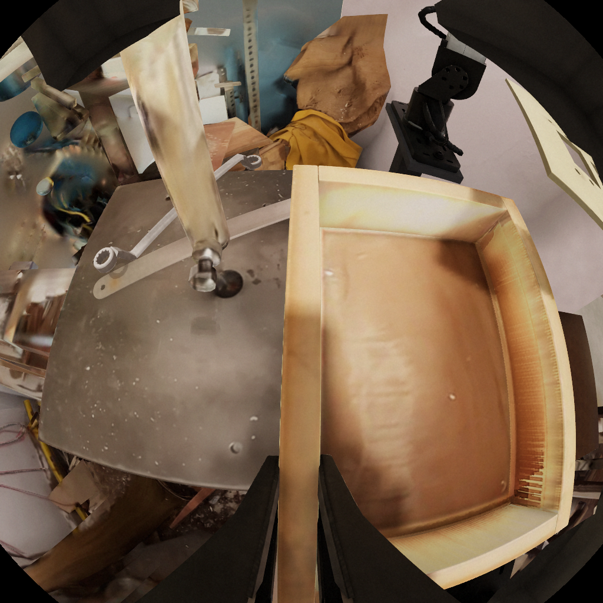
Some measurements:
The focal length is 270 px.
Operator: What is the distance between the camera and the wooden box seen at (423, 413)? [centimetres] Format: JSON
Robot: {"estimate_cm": 11.8}
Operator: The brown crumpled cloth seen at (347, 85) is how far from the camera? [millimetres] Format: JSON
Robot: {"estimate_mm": 594}
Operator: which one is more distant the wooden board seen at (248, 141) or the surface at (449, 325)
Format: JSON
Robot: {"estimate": "wooden board seen at (248, 141)"}
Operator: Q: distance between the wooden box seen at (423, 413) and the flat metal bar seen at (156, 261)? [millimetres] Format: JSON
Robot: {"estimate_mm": 234}
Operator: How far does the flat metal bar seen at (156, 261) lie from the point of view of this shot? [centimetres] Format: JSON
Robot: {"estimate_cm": 21.4}
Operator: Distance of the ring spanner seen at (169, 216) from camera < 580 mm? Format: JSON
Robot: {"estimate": true}
